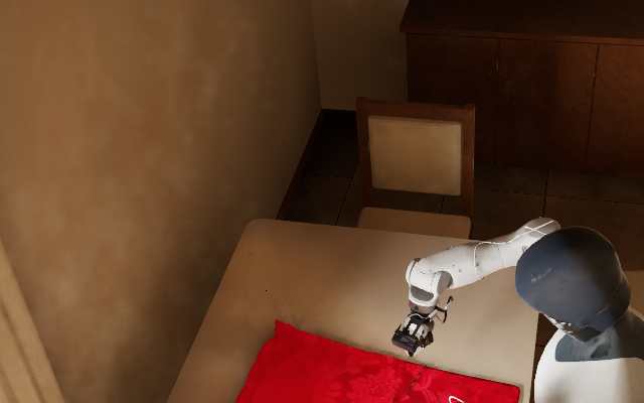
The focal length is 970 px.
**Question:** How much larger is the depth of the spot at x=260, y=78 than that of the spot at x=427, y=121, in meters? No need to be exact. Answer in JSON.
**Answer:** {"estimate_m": 0.5}

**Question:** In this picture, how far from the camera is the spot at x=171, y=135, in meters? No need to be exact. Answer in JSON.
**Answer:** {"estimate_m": 3.2}

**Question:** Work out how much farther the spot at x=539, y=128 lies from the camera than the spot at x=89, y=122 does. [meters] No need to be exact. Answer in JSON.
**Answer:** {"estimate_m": 1.7}

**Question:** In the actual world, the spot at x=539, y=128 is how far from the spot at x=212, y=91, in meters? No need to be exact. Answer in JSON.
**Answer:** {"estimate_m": 1.6}

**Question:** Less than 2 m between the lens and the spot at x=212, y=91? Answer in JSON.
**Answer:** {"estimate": false}

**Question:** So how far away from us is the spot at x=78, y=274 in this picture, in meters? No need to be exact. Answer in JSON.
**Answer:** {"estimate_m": 2.6}

